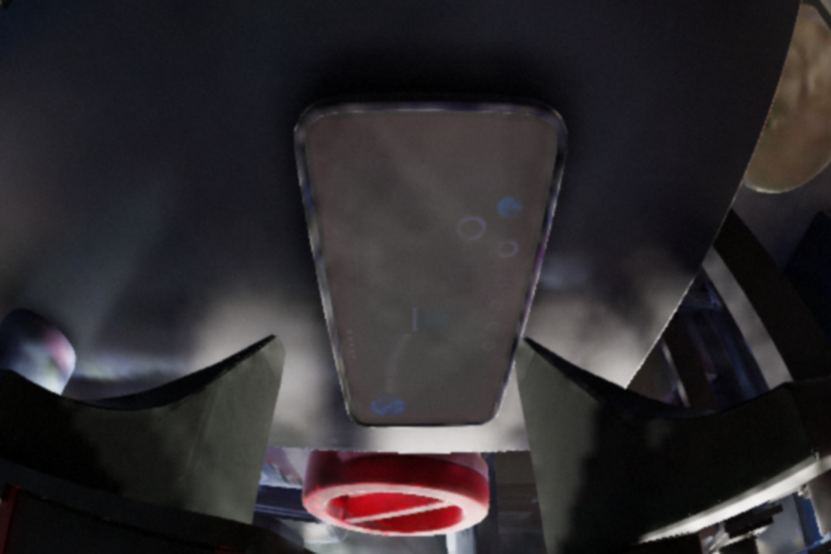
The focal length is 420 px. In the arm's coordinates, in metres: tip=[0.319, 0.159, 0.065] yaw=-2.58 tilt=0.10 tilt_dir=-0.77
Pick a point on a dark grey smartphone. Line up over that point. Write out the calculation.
Dark grey smartphone: at (464, 171)
Going straight down, the gripper lands at: (399, 304)
Error right in the picture ≈ 0.019 m
Error up in the picture ≈ 0.053 m
Picture right, in the arm's axes = (cos(yaw), sin(yaw)) = (cos(-2.58), sin(-2.58)) = (-0.846, -0.533)
Picture up, in the arm's axes = (-sin(yaw), cos(yaw)) = (0.533, -0.846)
Move = error right × picture right + error up × picture up = 0.019 × (-0.846, -0.533) + 0.053 × (0.533, -0.846) = (0.012, -0.055) m
New position = tip + move = (0.319, 0.159) + (0.012, -0.055) = (0.331, 0.104) m
Length of the move = √(0.012² + (-0.055)²) = 0.056 m
Already lined up (within 0.02 m)? 0.056 ≥ 0.02, so no
